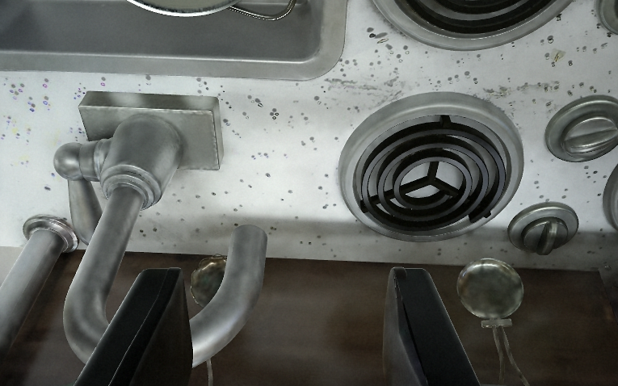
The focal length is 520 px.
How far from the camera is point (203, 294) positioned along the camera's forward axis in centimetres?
36.3

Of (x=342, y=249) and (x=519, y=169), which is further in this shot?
(x=342, y=249)

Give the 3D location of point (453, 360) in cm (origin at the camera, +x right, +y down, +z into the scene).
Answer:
(1.8, 2.1, 6.6)

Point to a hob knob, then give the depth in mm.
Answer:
(549, 230), 401 mm

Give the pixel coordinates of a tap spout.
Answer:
(82, 289)

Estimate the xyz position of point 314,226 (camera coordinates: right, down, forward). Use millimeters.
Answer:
(5, 28, 431)

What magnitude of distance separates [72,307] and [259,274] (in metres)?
0.089

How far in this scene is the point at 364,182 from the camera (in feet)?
1.233

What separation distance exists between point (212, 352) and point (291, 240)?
0.725ft

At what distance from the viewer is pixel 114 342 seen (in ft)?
0.226

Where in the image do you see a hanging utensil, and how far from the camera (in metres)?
[483,291], 0.365 metres

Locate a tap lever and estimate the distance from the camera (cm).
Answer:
[82, 202], 34.9 cm

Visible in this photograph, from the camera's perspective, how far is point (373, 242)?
442mm

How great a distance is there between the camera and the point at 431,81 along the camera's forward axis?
1.120 ft

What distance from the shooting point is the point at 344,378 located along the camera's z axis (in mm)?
373

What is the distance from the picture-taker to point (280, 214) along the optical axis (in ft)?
1.391

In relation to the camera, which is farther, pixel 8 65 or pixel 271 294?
pixel 271 294

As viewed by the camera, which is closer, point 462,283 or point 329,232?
point 462,283

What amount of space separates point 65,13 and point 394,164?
0.836 ft

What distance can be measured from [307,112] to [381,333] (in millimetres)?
179

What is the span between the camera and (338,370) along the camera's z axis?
0.378 metres
